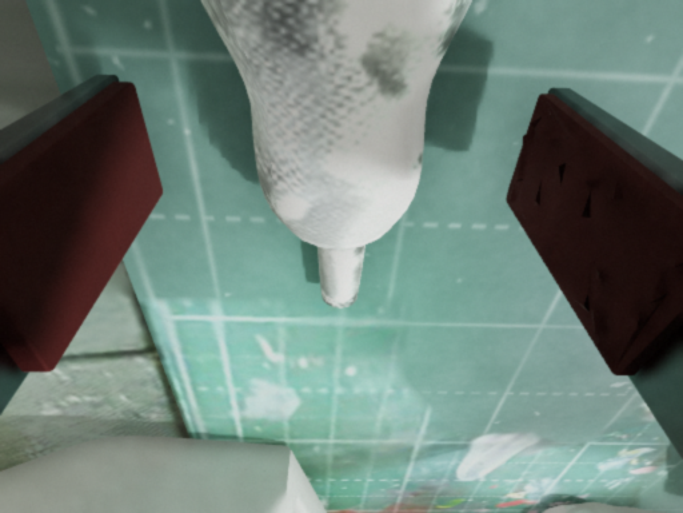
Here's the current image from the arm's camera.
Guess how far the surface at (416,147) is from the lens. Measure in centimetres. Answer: 7.3 cm
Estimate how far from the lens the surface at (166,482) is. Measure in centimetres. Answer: 15.6 cm
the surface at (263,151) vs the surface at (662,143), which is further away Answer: the surface at (662,143)
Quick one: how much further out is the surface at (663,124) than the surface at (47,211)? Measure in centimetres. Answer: 4.2 cm
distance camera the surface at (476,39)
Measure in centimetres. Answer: 7.9 cm
